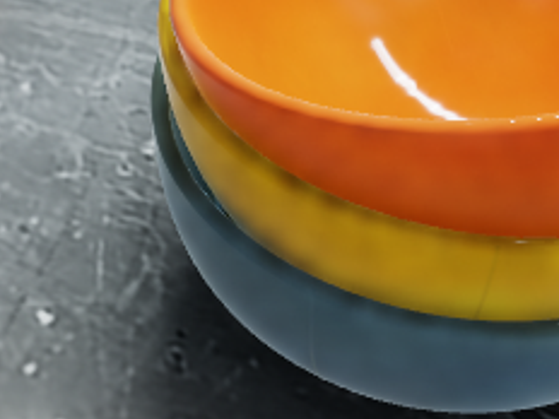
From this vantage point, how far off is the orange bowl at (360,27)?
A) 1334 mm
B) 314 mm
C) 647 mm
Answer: B
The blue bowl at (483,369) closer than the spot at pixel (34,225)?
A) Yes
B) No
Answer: A
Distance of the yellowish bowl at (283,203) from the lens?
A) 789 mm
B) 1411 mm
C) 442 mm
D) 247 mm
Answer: D
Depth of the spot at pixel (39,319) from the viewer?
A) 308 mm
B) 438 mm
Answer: A
